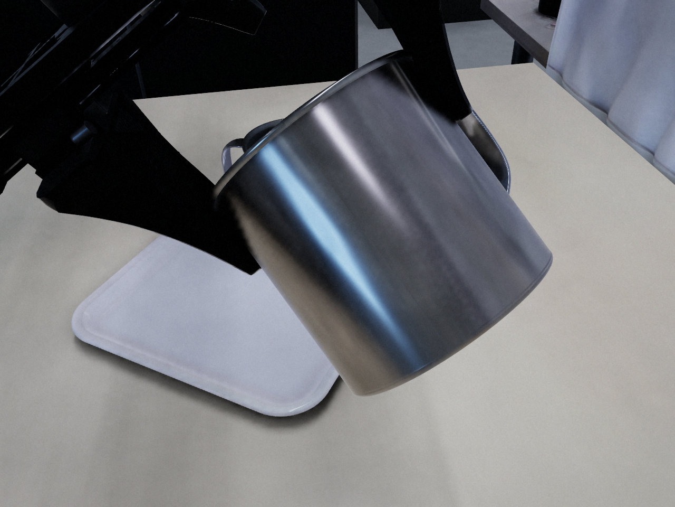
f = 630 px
Input: depth of the spot at pixel (327, 178)
Give it in cm. Leave out the unit.
Output: 16.9
Input: Are the camera and the spot at pixel (170, 97) separated by more than 200 cm?
Output: nope
Input: Depth-wise, how much farther is the spot at pixel (592, 441) than the spot at pixel (299, 178), in cm? Leave out the unit.
Output: 19.2
